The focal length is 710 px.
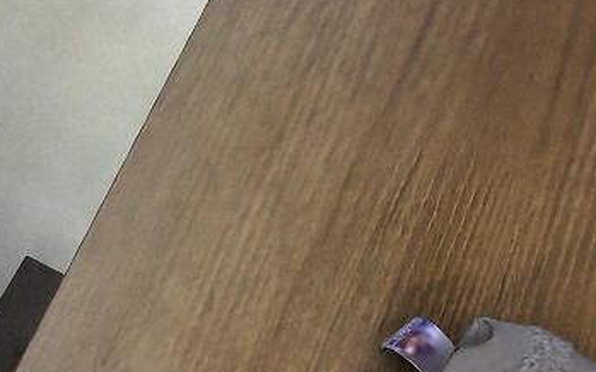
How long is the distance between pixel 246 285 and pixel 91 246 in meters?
0.06

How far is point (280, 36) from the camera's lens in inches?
11.29

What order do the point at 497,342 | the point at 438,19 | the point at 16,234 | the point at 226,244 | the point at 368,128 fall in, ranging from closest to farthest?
the point at 497,342 → the point at 226,244 → the point at 368,128 → the point at 438,19 → the point at 16,234

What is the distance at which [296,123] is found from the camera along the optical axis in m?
0.28

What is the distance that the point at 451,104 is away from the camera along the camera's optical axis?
11.29 inches

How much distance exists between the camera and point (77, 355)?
0.767ft

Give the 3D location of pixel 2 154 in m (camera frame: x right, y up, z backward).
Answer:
(-0.422, 0.045, -0.979)

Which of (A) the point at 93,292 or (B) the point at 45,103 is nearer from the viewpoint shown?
(A) the point at 93,292

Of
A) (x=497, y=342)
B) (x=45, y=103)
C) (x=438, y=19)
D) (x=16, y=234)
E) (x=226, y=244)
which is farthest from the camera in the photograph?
(x=45, y=103)

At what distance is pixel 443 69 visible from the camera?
0.29 meters

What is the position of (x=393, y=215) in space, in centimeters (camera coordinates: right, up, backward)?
(3.4, -1.1, -26.7)

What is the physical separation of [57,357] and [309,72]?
14.2 centimetres

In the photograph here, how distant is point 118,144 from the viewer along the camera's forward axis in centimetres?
100.9

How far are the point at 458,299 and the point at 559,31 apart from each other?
0.12 m

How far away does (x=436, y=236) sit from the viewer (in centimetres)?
26.7

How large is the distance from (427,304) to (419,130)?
67 millimetres

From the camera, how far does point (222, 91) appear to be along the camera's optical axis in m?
0.28

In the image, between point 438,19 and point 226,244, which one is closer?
point 226,244

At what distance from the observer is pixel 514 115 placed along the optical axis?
0.29 m

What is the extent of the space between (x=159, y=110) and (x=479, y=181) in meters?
0.12

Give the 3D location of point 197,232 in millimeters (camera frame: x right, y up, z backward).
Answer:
(-36, -17, -254)

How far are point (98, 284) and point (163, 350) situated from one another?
32mm

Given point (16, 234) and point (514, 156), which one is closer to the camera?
point (514, 156)
